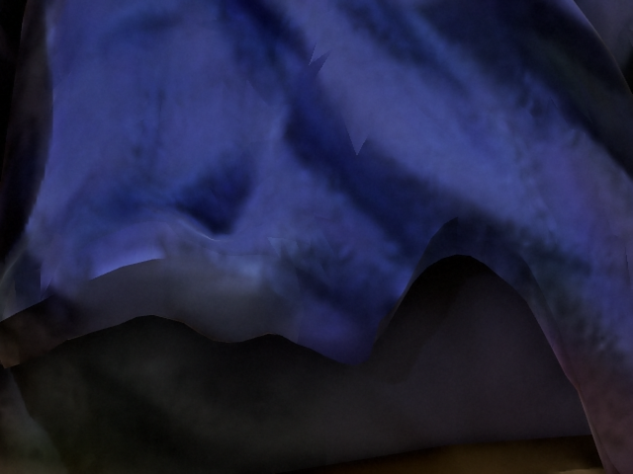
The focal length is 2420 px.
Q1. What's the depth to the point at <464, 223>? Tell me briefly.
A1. Around 684 mm.

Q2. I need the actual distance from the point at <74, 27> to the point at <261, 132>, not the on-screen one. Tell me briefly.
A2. 61 mm

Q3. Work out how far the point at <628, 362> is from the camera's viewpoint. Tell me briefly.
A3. Roughly 696 mm.

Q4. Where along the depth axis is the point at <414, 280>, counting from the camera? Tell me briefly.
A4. It's 712 mm away.

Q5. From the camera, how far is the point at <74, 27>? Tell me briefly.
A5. Approximately 688 mm.

